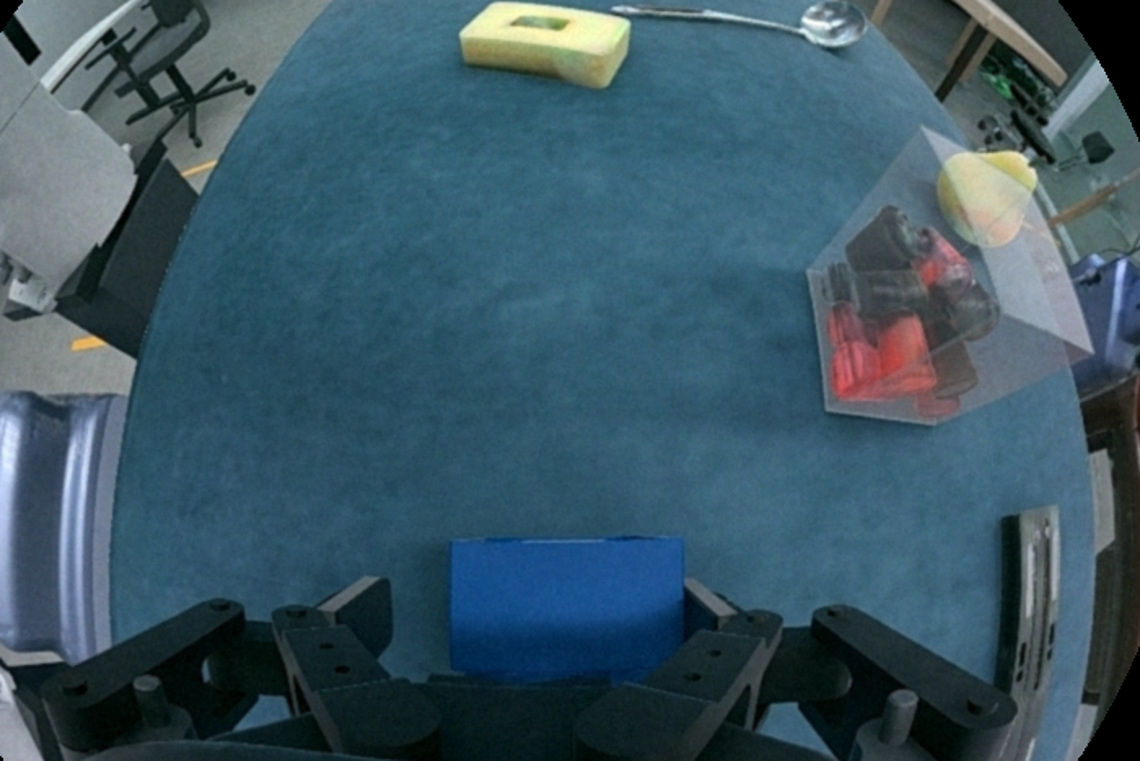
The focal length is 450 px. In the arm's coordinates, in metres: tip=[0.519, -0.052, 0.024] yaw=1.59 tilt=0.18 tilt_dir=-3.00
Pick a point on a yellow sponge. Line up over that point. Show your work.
Yellow sponge: pixel (495, 36)
Where the gripper would land: (531, 600)
Offset right in the picture ≈ -0.029 m
Offset up in the picture ≈ 0.332 m
Picture right, in the arm's axes = (cos(yaw), sin(yaw)) = (cos(1.59), sin(1.59)) = (-0.019, 1.000)
Picture up, in the arm's axes = (-sin(yaw), cos(yaw)) = (-1.000, -0.019)
Move = offset right × picture right + offset up × picture up = -0.029 × (-0.019, 1.000) + 0.332 × (-1.000, -0.019) = (-0.331, -0.035) m
Goal = tip + move = (0.519, -0.052) + (-0.331, -0.035) = (0.188, -0.087) m
Distance to move = √((-0.331)² + (-0.035)²) = 0.333 m
Lined up before moving (within 0.02 m)? 0.333 ≥ 0.02, so no
